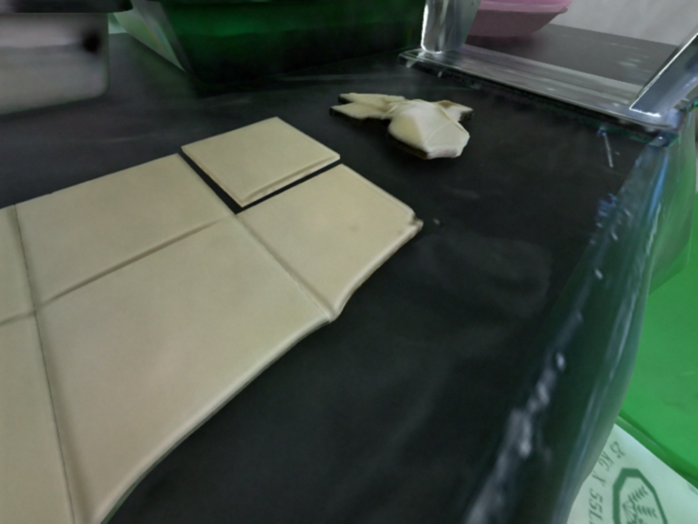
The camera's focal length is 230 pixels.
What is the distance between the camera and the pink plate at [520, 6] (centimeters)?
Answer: 26.1 centimetres
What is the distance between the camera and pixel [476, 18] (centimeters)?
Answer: 27.4 centimetres
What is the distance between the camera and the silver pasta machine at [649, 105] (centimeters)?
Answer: 14.1 centimetres
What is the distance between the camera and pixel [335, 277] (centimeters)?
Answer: 6.7 centimetres
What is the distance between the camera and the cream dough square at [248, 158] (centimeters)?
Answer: 10.1 centimetres
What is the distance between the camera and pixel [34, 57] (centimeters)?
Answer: 10.8 centimetres
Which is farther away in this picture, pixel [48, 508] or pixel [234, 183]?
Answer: pixel [234, 183]
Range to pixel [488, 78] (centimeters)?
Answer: 17.4 centimetres
